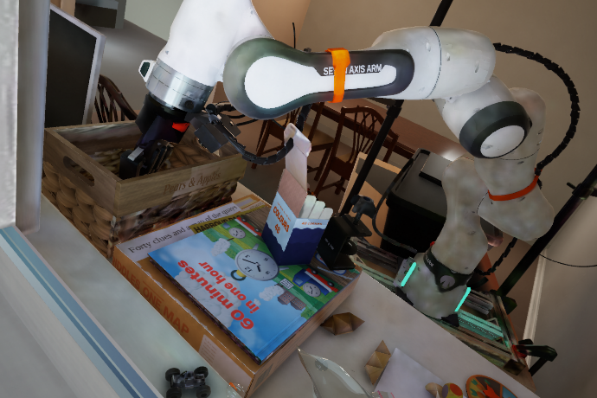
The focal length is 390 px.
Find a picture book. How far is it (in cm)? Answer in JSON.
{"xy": [252, 285], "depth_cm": 51.7}
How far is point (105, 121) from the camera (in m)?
1.76
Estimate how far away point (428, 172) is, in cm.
138.3
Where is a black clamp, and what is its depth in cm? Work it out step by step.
Pixel: (348, 225)
Opposite edges: (329, 268), (366, 196)
Size in the image = √((366 - 329)² + (268 - 196)²) = 81 px
Physical size ≈ 12.4 cm
Depth = focal length · physical size / size in the image = 390 · 12.4 / 81 = 59.7 cm
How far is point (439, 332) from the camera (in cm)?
65.5
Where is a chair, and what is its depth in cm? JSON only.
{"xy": [112, 91], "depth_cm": 159.1}
